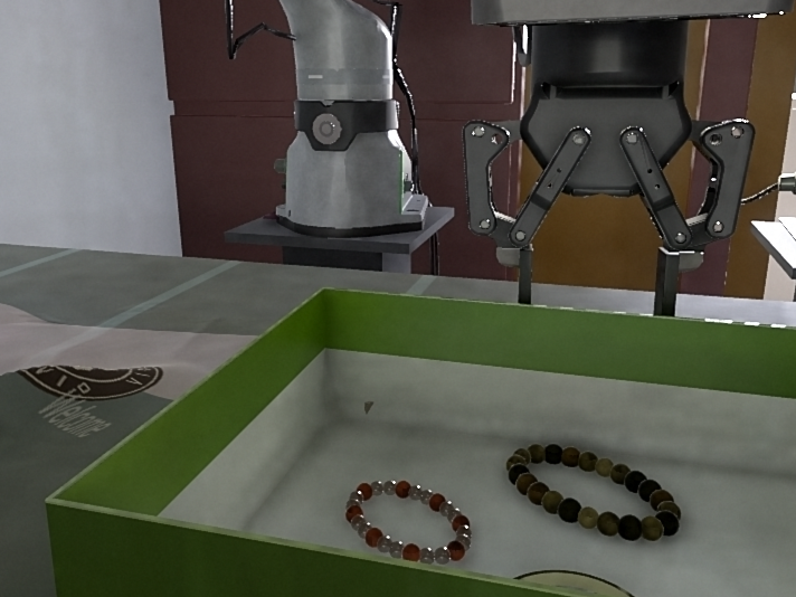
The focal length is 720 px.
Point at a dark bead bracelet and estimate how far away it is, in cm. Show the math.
Location: (515, 471)
Opposite edges: (505, 461), (679, 521)
Apparent size = √((679 - 505)² + (521 - 461)²) = 184 px
Real size ≈ 8.0 cm
Distance = focal length · real size / apparent size = 720 · 8.0 / 184 = 31.3 cm
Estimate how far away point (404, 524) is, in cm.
30.2
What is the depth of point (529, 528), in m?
0.300
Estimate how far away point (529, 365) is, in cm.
36.0
